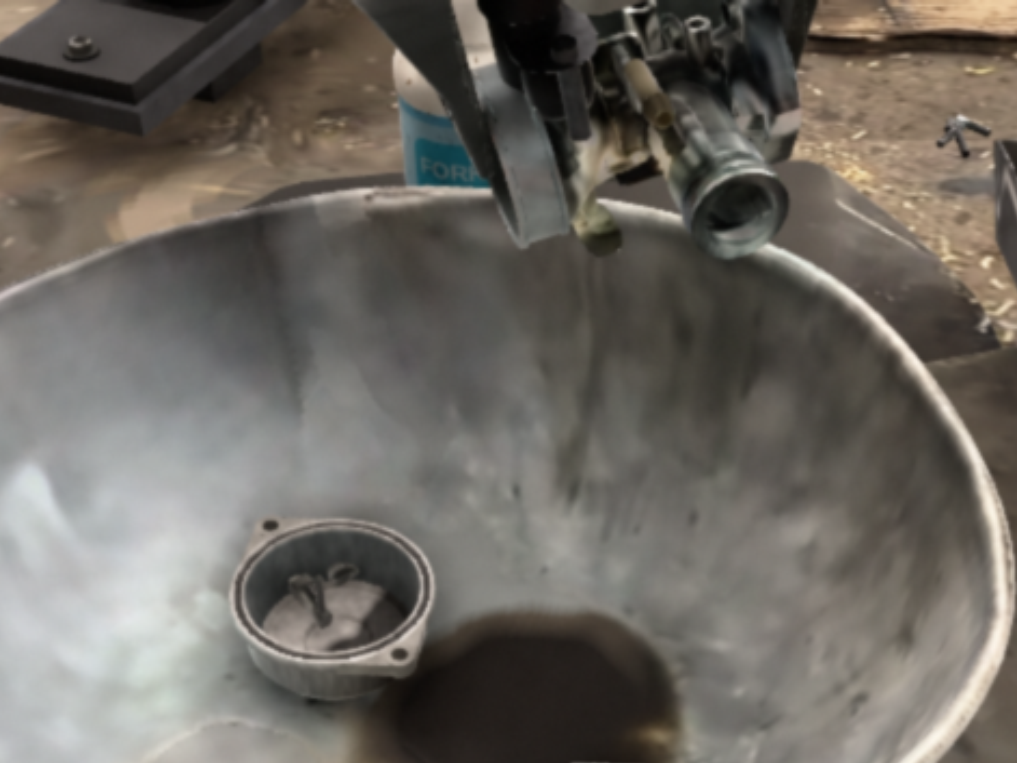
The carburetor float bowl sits 522 mm from the camera.
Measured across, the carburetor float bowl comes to 55 mm.
